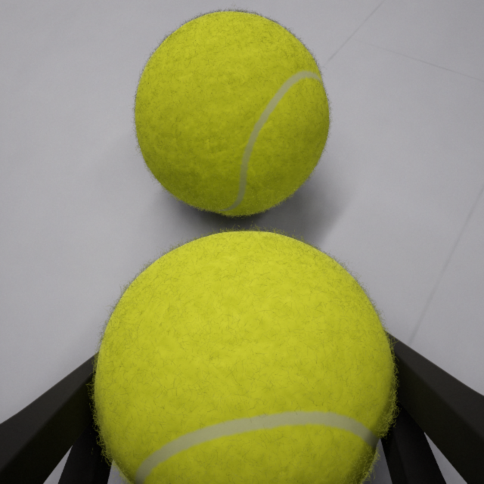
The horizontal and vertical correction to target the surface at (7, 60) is 5.0 inches left and 2.2 inches up.
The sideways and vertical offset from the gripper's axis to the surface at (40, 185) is 3.3 inches left and 0.6 inches up.
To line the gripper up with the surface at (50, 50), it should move 4.1 inches left and 2.4 inches up.
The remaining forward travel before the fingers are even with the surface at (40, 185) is 3.3 inches.
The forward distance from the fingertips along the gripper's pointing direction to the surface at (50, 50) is 6.7 inches.
